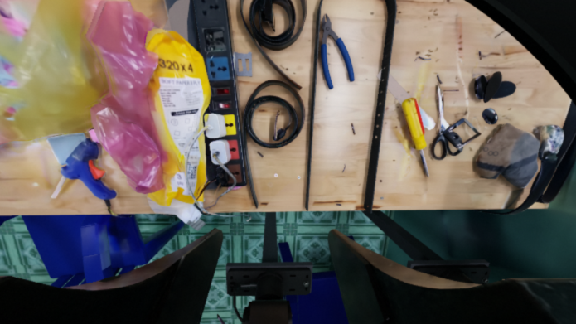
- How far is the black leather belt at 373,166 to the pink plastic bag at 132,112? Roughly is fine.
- ~46 cm
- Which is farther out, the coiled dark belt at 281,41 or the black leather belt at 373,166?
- The black leather belt
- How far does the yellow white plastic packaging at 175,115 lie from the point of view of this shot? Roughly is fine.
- ~26 cm
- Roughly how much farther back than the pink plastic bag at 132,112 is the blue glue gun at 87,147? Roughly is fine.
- ~6 cm
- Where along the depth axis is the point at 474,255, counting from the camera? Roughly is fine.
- ~67 cm
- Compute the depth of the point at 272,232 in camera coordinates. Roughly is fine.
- ~62 cm
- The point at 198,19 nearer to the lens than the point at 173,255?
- No
